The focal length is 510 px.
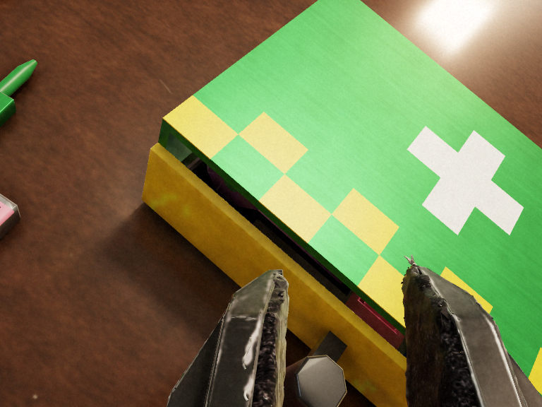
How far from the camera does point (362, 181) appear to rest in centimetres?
17.4

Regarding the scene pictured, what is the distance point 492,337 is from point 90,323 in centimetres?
14.1

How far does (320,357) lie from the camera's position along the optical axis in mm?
155

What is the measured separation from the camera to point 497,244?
0.589 ft

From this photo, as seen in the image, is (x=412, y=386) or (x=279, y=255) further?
(x=279, y=255)

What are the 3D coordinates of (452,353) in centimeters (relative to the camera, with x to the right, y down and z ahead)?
(3.0, 2.5, 8.5)

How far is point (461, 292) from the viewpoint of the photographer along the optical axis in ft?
0.344

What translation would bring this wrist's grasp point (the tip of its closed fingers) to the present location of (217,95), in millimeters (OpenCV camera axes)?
(-36, -54, 49)

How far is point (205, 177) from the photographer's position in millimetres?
213

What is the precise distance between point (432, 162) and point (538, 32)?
0.230m

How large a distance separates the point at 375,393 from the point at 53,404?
0.111m

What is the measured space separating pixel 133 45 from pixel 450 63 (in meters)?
0.185

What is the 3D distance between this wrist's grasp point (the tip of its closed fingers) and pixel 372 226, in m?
0.047

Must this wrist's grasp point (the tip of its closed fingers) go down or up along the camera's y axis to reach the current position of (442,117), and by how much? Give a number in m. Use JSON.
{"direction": "up", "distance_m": 0.052}

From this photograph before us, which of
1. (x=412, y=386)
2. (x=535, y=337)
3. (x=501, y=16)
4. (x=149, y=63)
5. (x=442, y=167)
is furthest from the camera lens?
(x=501, y=16)

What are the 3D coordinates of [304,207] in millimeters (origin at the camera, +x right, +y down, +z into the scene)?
(11, 1, 163)

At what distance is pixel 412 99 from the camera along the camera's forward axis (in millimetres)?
200

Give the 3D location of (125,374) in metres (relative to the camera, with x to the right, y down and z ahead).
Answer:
(-0.050, 0.059, 0.178)

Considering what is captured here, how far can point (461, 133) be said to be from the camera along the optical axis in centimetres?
20.0

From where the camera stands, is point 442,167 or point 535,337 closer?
point 535,337

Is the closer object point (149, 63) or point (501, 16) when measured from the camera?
point (149, 63)

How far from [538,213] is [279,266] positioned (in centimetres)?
10.3

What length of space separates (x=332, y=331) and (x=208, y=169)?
3.05 inches

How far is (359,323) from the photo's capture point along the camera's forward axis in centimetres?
16.6

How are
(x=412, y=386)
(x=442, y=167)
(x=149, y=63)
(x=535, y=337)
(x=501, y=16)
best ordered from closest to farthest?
(x=412, y=386) < (x=535, y=337) < (x=442, y=167) < (x=149, y=63) < (x=501, y=16)

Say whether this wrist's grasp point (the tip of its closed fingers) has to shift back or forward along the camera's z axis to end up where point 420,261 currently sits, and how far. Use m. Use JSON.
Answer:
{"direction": "forward", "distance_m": 0.043}

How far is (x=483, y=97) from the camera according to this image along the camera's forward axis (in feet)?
0.992
